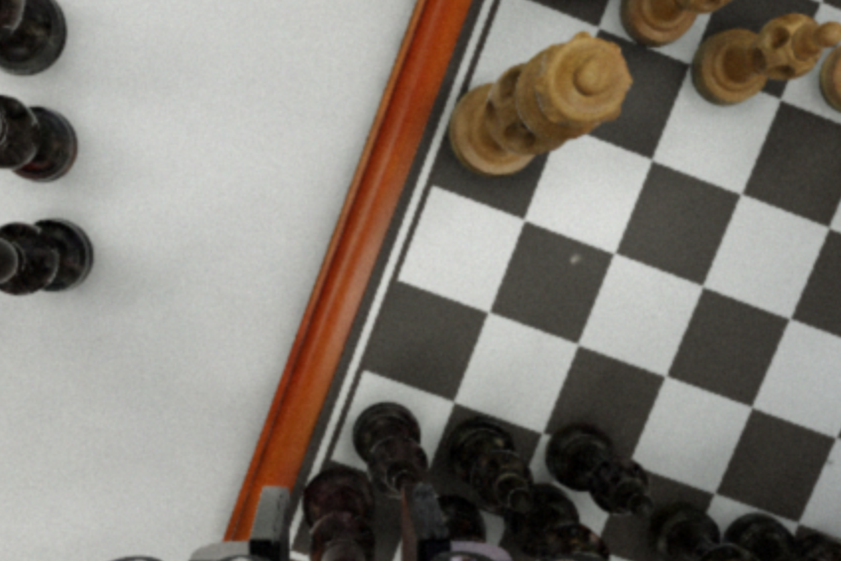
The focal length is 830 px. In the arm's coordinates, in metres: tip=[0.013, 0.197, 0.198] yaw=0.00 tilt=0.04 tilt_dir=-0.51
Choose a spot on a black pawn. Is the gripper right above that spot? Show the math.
Black pawn: at (490, 447)
Spot straight below the gripper: (332, 405)
Gap right in the image: about 0.061 m
Gap up in the image: about -0.014 m
Image right, in the arm's axes = (cos(yaw), sin(yaw)) = (cos(0.00), sin(0.00)) = (1.000, 0.000)
Image up, in the arm's axes = (-sin(yaw), cos(yaw)) = (0.000, 1.000)
Move = gap right * image right + gap up * image up = 0.061 * (1.000, 0.000) + (-0.014) * (0.000, 1.000) = (0.061, -0.014) m
Goal = tip + move = (0.013, 0.197) + (0.061, -0.014) = (0.074, 0.183) m
Length of the move = sqrt(0.061^2 + (-0.014)^2) = 0.063 m
Lined up (within 0.02 m)? 0.063 >= 0.02, so no
